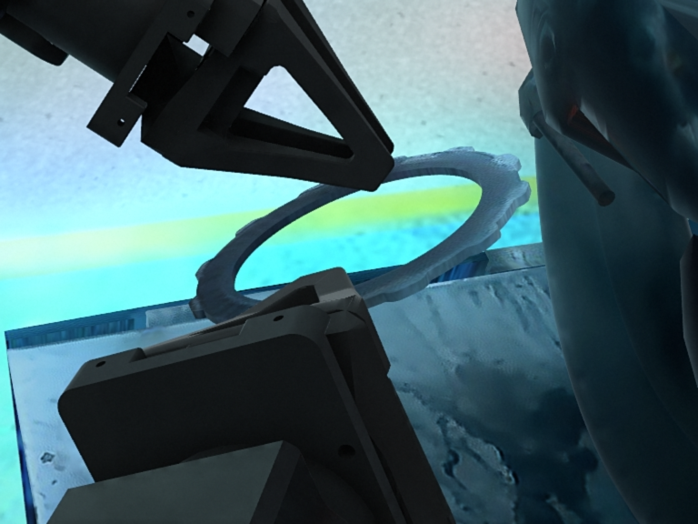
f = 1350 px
What's the depth of the toothed ring at column 498, row 206 in this frame? Reply in plain English.
The camera is 44.0 centimeters from the toothed ring at column 498, row 206.
How do point column 186, row 398 and point column 294, row 65 compare, which is closer to the camera? Reply in plain English.
Pretty sure it's point column 186, row 398.
What is the depth value of point column 284, row 150? Reply in plain English.
Somewhere near 49.7 centimeters.
is point column 287, row 333 more distant from the lens than point column 12, row 3
Answer yes or no.
no
How far from the camera would you say point column 85, row 387 is? Reply in plain English.
Looks like 30.1 centimeters.
Length of the straight line joining point column 85, row 387 and the toothed ring at column 498, row 206? Reply in plain English.
Looks like 18.1 centimeters.
